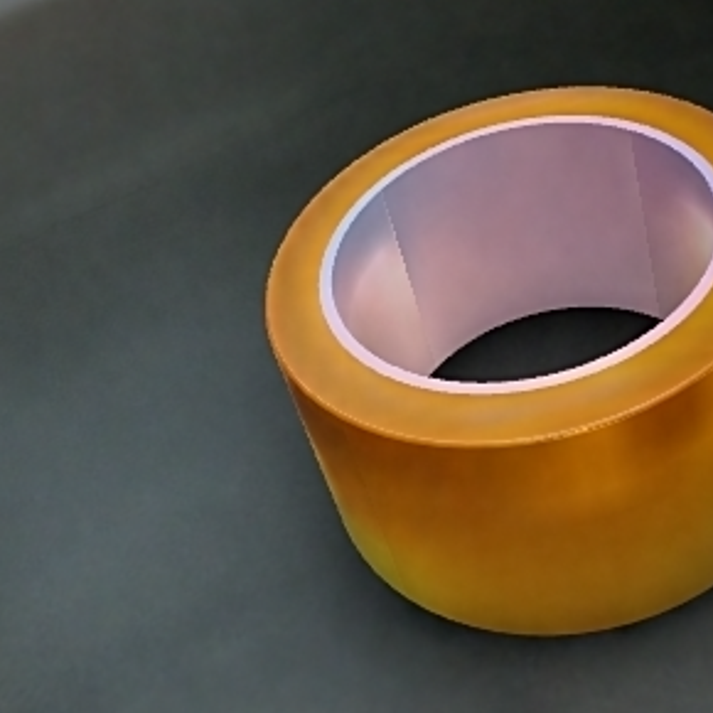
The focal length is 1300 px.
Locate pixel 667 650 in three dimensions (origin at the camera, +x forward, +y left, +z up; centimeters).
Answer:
(23.5, -5.5, -5.2)

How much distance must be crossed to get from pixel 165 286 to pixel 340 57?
11.5cm

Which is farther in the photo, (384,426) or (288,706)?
(288,706)

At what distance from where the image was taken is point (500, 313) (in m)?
0.304

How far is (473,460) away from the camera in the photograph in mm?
212

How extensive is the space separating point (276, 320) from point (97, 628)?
3.08 inches

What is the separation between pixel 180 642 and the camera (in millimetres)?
266

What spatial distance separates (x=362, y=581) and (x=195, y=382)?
81 millimetres

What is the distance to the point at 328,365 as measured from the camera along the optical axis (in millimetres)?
232

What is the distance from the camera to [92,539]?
0.293 metres

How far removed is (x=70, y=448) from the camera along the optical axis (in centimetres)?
31.7

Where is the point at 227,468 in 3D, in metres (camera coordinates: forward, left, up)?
(0.298, 0.029, -0.025)

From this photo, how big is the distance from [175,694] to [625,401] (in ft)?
0.356

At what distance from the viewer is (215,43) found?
0.456 meters

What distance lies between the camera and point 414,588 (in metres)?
0.250
